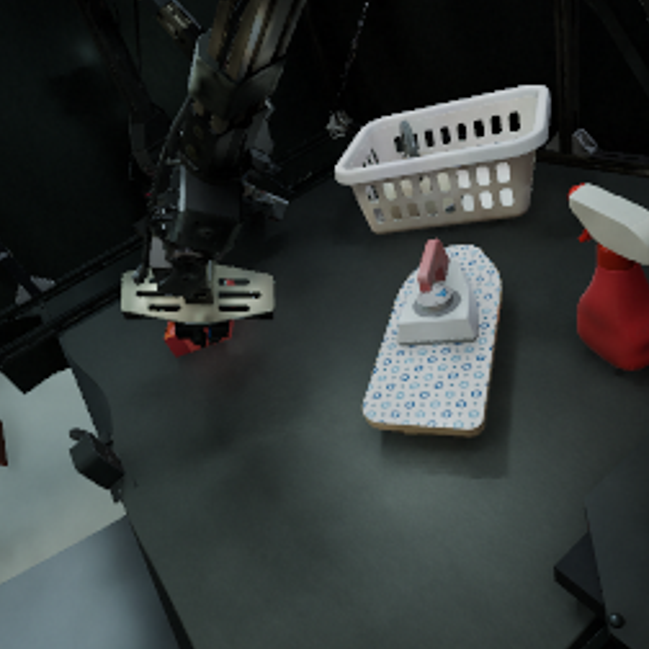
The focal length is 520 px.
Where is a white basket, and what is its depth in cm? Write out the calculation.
Location: (511, 184)
Edges: (353, 188), (540, 146)
Span in pixels = √((540 - 353)² + (188 - 146)²) = 192 px
Actual span ≈ 24.2 cm
Depth = focal length · actual span / span in pixels = 520 · 24.2 / 192 = 65.5 cm
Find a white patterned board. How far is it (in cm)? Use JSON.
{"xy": [444, 405], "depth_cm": 44.1}
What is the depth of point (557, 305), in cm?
54.5
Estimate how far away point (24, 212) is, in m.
0.925
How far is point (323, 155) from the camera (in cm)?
111.9
